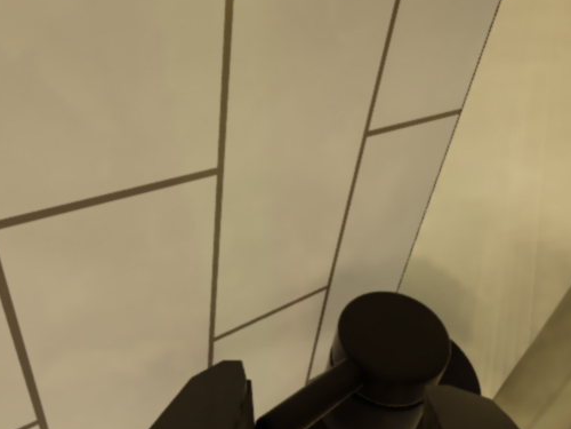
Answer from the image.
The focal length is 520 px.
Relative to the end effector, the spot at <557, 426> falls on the right.
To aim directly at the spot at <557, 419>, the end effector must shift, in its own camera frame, down.
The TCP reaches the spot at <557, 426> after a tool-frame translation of 7.4 cm to the right, 5.3 cm down and 5.8 cm forward.
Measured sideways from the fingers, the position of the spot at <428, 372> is 2.0 cm to the right.
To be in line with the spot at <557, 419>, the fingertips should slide 7.0 cm to the right.
